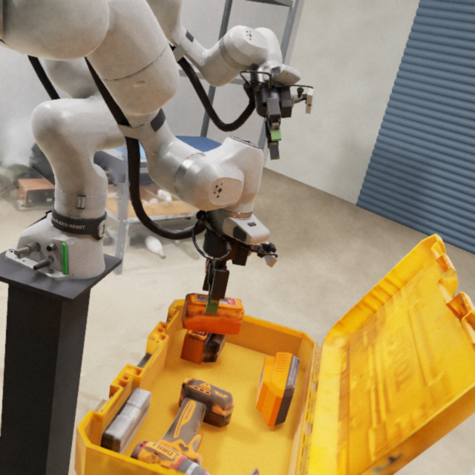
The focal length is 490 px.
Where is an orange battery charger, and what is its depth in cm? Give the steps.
Pixel: (270, 401)
Edges: (266, 425), (284, 352)
Size in pixels = √((284 − 266)² + (425 − 352)²) = 75 px
Real size ≈ 14.8 cm
Distance from the camera = focal length × real size ÷ size in pixels = 490 × 14.8 ÷ 75 = 96.7 cm
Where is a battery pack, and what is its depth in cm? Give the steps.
Pixel: (206, 344)
Edges: (183, 343), (220, 351)
Size in pixels = √((220 − 183)² + (351 − 343)²) = 38 px
Real size ≈ 8.3 cm
Distance from the camera = focal length × real size ÷ size in pixels = 490 × 8.3 ÷ 38 = 107.0 cm
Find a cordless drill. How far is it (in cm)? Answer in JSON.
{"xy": [210, 406], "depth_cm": 87.3}
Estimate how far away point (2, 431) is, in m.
1.276
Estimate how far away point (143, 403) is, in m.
0.829
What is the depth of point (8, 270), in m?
1.085
